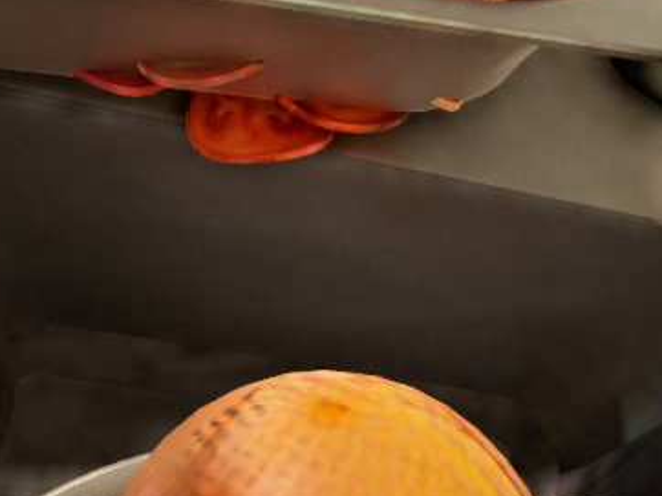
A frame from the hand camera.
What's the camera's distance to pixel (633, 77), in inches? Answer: 14.5
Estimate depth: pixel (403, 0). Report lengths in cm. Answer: 23.1
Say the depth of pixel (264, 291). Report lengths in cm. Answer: 43.7
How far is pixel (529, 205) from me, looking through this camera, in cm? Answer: 33.8
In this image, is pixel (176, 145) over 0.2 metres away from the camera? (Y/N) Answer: Y.
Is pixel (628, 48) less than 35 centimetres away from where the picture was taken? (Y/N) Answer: Y.
